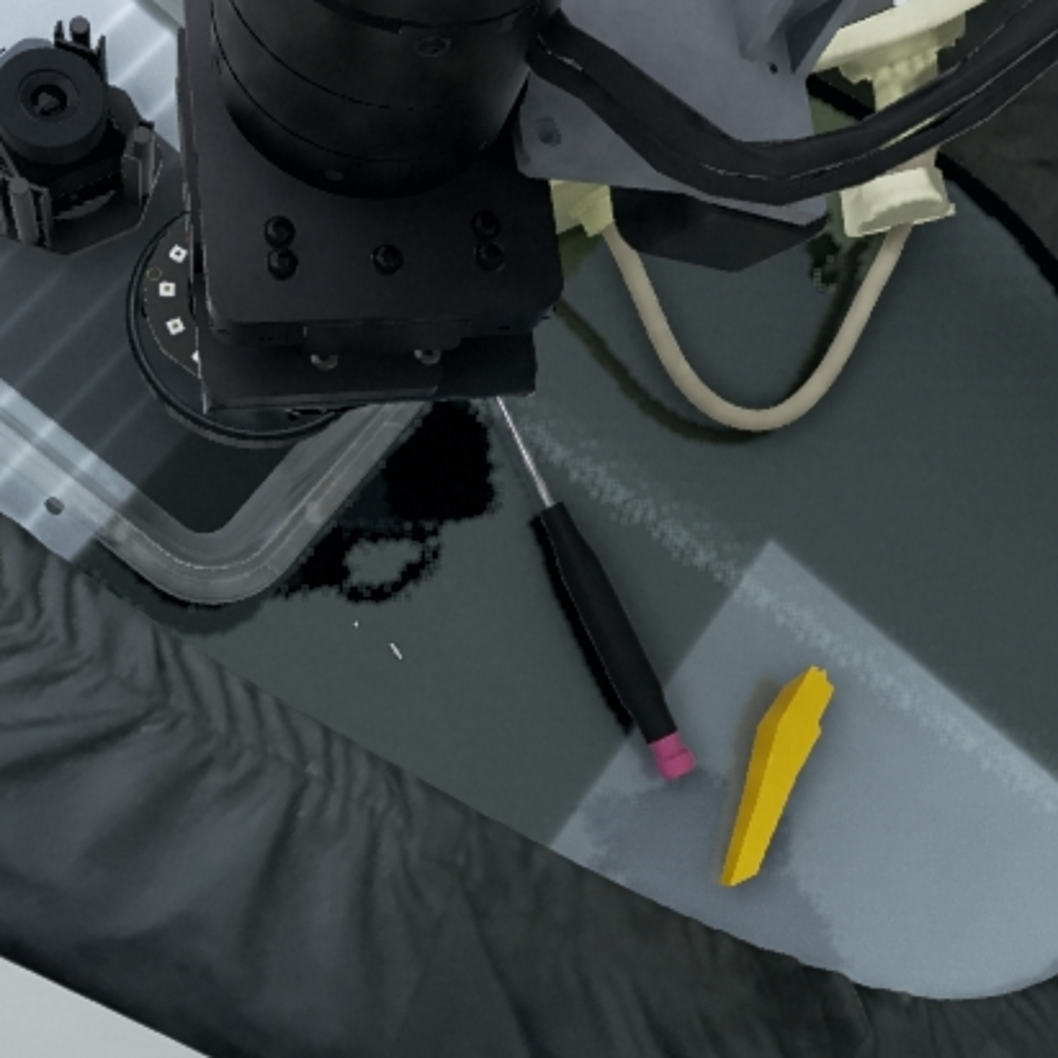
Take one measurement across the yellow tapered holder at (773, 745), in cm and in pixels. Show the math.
Actual size ≈ 6.8 cm
Opposite edges: (720, 880), (817, 666)
Size in pixels = √((817 - 720)² + (880 - 666)²) = 235 px
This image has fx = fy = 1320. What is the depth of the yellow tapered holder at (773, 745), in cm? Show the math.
Depth = focal length · actual size / size in pixels = 1320 · 6.8 / 235 = 38.2 cm
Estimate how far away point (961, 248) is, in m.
0.452
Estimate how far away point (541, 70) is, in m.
0.208
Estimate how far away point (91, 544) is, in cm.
37.1
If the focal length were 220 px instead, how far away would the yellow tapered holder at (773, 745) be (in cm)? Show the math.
Depth = focal length · actual size / size in pixels = 220 · 6.8 / 235 = 6.4 cm
